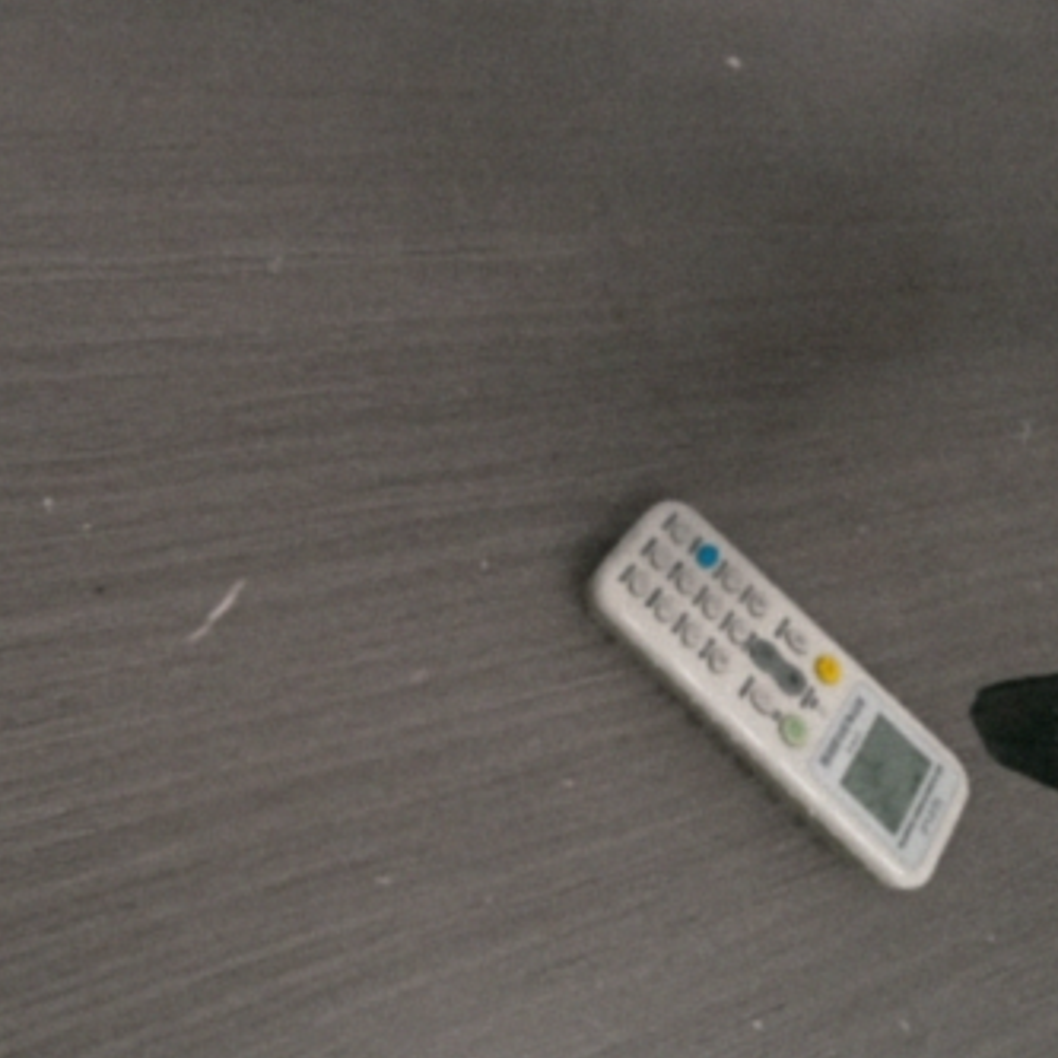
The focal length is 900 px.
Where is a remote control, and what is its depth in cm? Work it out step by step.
Pixel: (741, 646)
Edges: (620, 540), (943, 849)
Apparent size = √((943 − 620)² + (849 − 540)²) = 447 px
Real size ≈ 13.2 cm
Distance from the camera = focal length × real size ÷ apparent size = 900 × 13.2 ÷ 447 = 26.6 cm
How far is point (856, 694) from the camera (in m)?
0.279
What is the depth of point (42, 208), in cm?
29.0
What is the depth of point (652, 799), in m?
0.272
